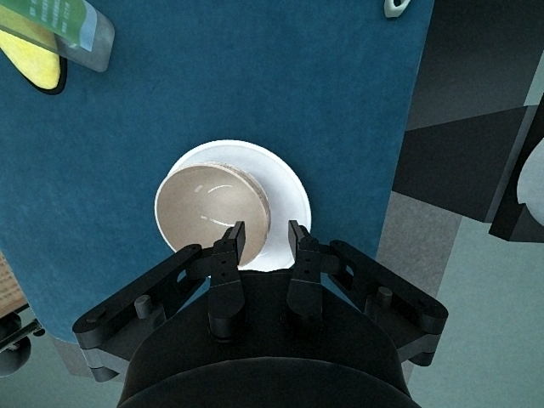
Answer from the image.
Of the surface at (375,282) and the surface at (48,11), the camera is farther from the surface at (48,11).
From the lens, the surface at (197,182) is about 7.7 inches away.
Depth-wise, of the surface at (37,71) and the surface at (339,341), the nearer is the surface at (339,341).
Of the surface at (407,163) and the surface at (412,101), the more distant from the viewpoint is the surface at (412,101).
